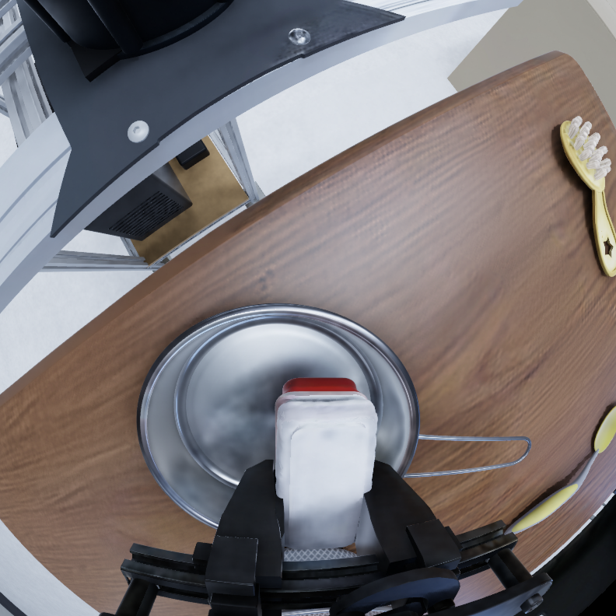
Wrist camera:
Q1. Along the line the hand is pointing, how far ahead of the fingertips does the yellow hairbrush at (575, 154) lie?
A1. 0.024 m

Q2. what correction lines the end effector up with the yellow hairbrush? horizontal and vertical
A2. 0.159 m right / 0.144 m up

